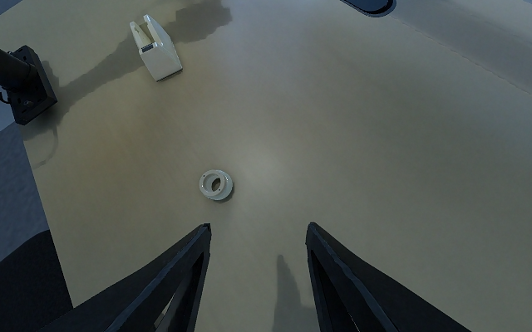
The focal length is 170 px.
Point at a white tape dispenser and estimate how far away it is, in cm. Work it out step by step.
Location: (149, 35)
Endpoints: (143, 23), (169, 75)
Size in pixels = √((169 − 143)² + (75 − 23)²) = 58 px
Real size ≈ 11.7 cm
Distance = focal length × real size ÷ size in pixels = 170 × 11.7 ÷ 58 = 34.3 cm
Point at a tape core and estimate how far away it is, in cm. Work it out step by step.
Location: (224, 183)
Endpoints: (199, 183), (226, 183)
Size in pixels = 226 − 199 = 27 px
Real size ≈ 4.0 cm
Distance = focal length × real size ÷ size in pixels = 170 × 4.0 ÷ 27 = 25.2 cm
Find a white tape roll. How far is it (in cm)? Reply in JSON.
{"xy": [229, 183], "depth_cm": 24.4}
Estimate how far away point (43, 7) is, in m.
0.473
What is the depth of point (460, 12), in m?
0.285
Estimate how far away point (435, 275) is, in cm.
19.8
